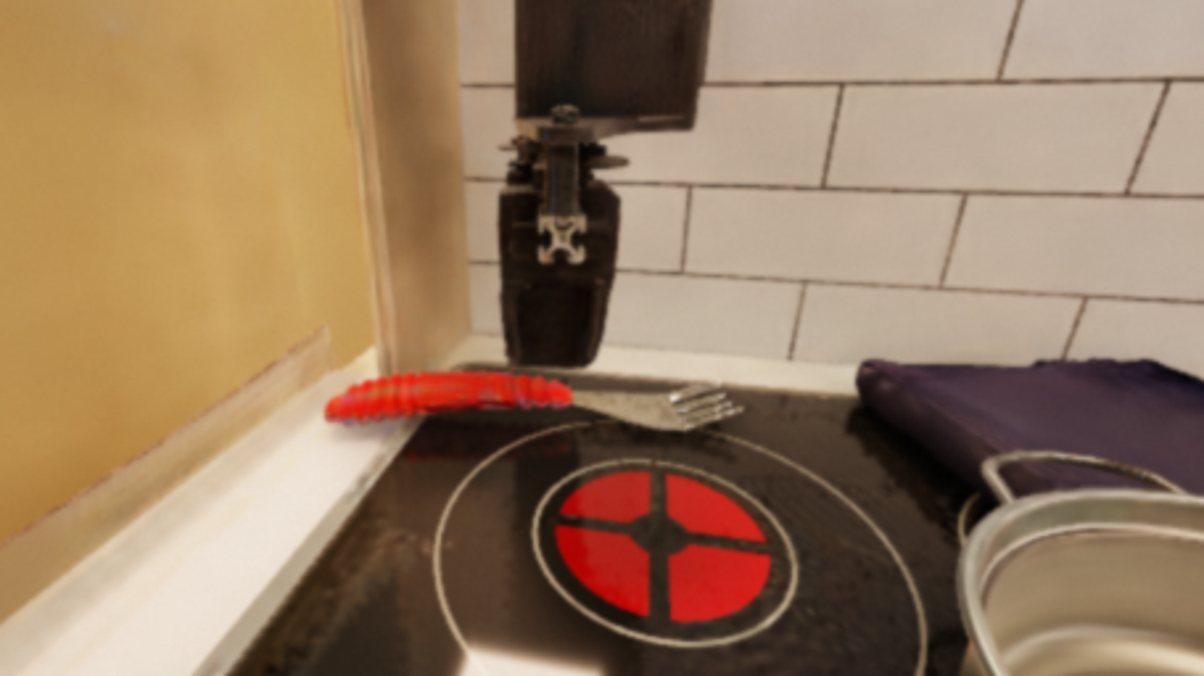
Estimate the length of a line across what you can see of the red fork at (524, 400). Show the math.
Physical size ≈ 13.1 cm
Endpoints: (332, 397), (736, 404)
Apparent size = √((736 - 332)² + (404 - 397)²) = 404 px
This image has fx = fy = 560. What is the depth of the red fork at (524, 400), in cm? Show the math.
Depth = focal length × physical size / apparent size = 560 × 13.1 / 404 = 18.2 cm
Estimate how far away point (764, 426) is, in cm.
18.2
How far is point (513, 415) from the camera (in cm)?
18.9
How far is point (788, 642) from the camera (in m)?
0.11
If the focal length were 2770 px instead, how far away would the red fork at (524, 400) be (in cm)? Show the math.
Depth = focal length × physical size / apparent size = 2770 × 13.1 / 404 = 89.8 cm
